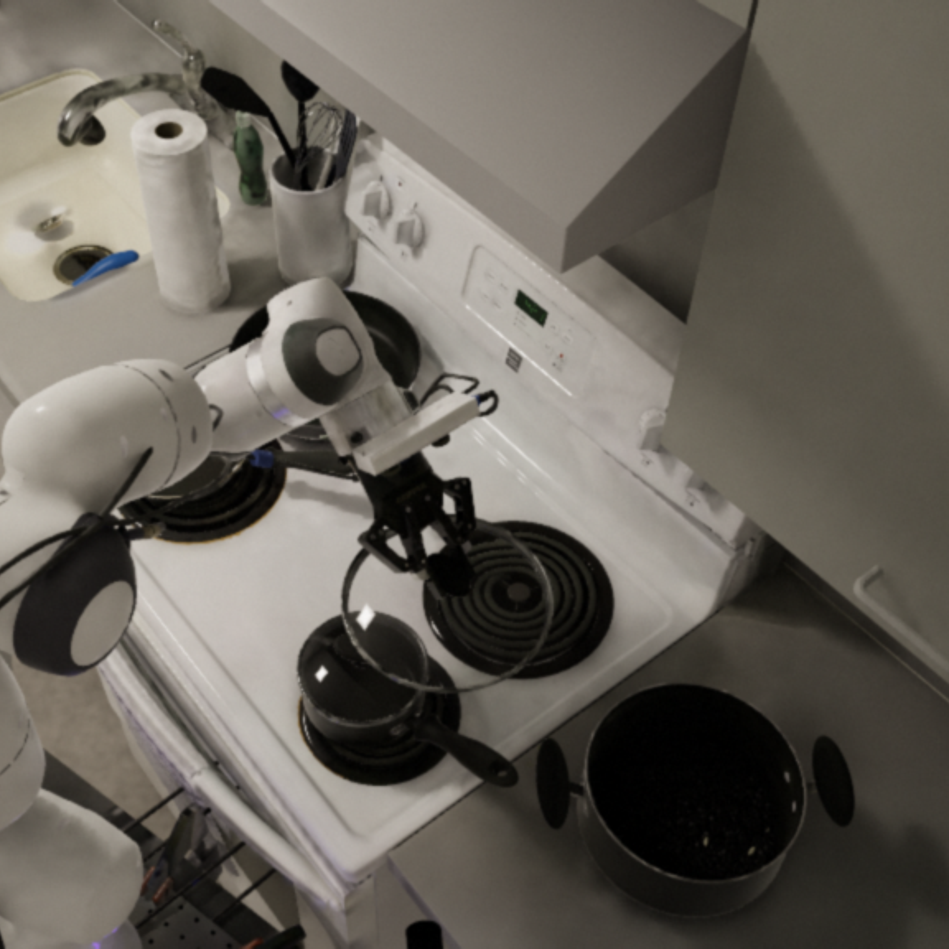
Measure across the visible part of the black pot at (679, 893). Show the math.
Real size ≈ 23.4 cm
Opposite edges: (624, 698), (770, 882)
Apparent size = √((770 - 624)² + (882 - 698)²) = 235 px
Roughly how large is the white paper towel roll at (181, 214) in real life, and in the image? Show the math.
Real size ≈ 30.5 cm
Opposite edges: (164, 108), (198, 312)
Apparent size = √((198 - 164)² + (312 - 108)²) = 207 px
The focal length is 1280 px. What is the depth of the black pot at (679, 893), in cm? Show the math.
Distance = focal length · real size / apparent size = 1280 · 23.4 / 235 = 127.5 cm
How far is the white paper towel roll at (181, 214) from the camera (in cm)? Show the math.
Distance = focal length · real size / apparent size = 1280 · 30.5 / 207 = 188.6 cm
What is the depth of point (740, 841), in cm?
136.6
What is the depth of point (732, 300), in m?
0.97
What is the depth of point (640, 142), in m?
0.84
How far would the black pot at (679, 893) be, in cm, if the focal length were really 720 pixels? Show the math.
Distance = focal length · real size / apparent size = 720 · 23.4 / 235 = 71.7 cm
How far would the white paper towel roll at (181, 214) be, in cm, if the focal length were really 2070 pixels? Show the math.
Distance = focal length · real size / apparent size = 2070 · 30.5 / 207 = 305.0 cm
